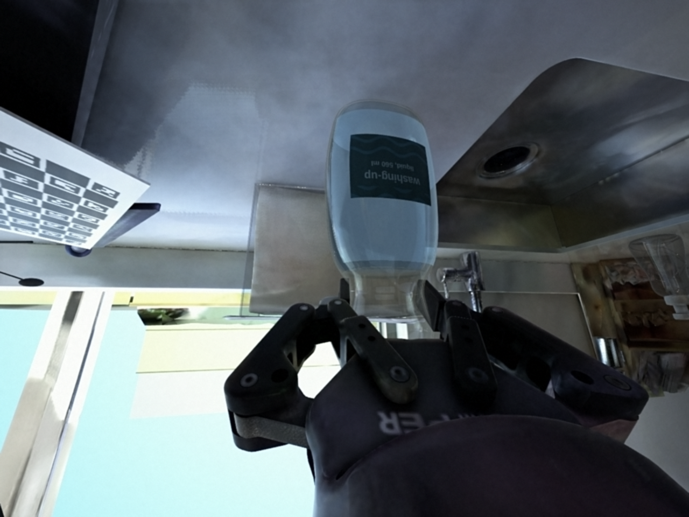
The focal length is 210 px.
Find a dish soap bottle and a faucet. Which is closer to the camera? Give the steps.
Dish soap bottle: pixel (367, 240), depth ≈ 13.8 cm
Faucet: pixel (472, 264), depth ≈ 59.2 cm
Depths: 13.8 < 59.2
Closer to the camera: dish soap bottle
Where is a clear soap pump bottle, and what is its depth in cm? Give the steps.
Pixel: (672, 278)
Edges: (654, 234), (662, 296)
Span in the image = √((662 − 654)² + (296 − 234)²) = 63 px
True span ≈ 14.0 cm
Distance = focal length × true span ÷ span in the image = 210 × 14.0 ÷ 63 = 46.7 cm
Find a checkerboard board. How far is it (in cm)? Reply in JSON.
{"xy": [89, 185], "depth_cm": 15.9}
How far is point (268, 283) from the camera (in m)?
0.264
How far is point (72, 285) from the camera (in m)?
0.502
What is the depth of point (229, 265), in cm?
56.9
